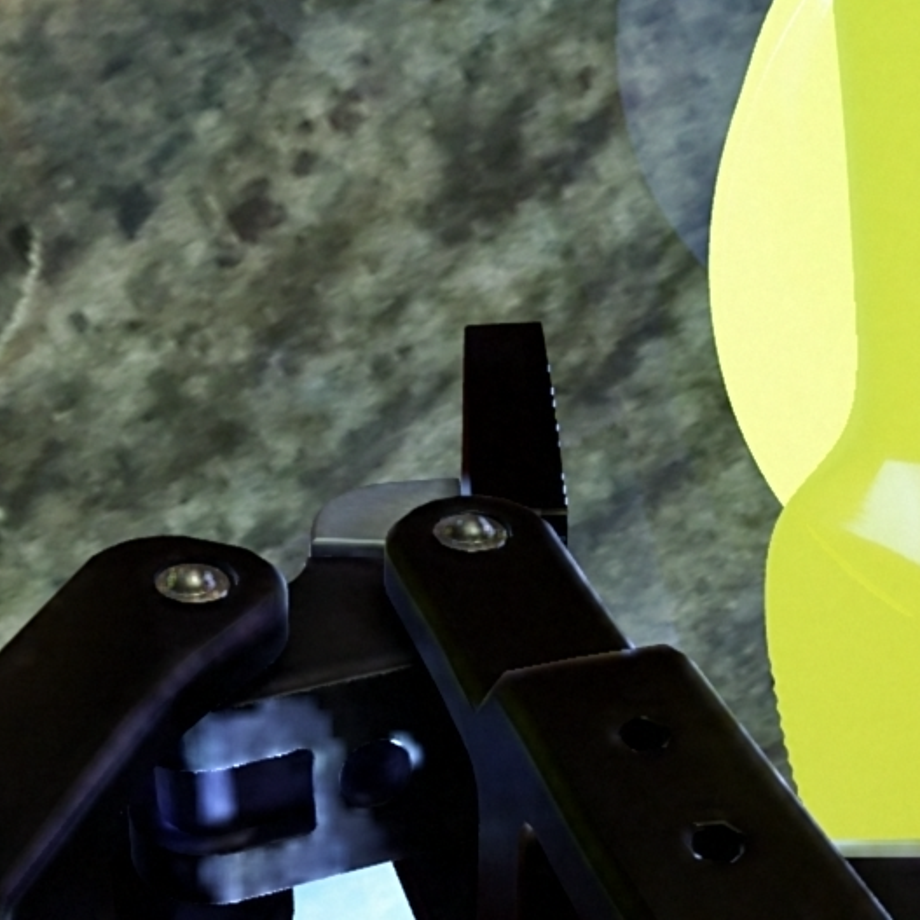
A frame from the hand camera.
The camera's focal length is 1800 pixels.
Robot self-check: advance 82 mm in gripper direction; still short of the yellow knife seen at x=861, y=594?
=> No.
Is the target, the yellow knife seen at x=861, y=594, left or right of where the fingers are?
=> Right.
